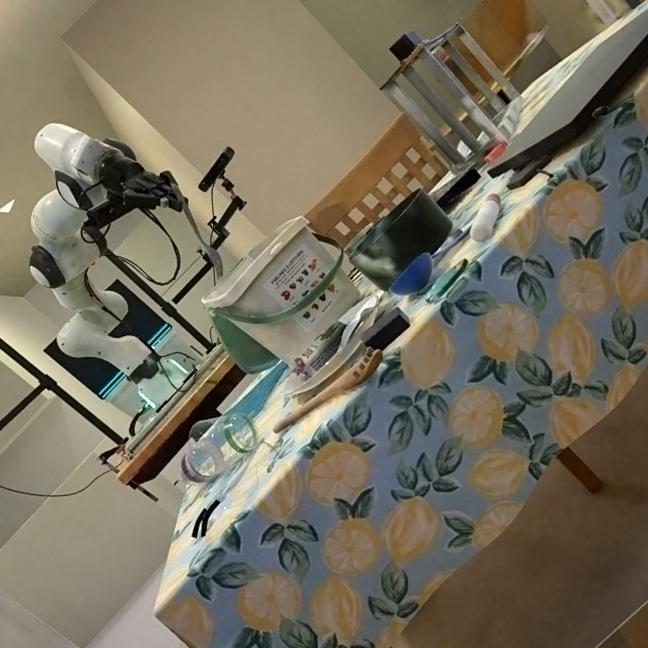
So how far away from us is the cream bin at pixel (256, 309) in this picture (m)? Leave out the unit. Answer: 1.157
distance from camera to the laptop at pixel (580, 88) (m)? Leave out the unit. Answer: 0.882
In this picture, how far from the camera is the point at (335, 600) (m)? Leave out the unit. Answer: 0.745
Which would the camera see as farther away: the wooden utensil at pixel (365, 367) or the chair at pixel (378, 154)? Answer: chair
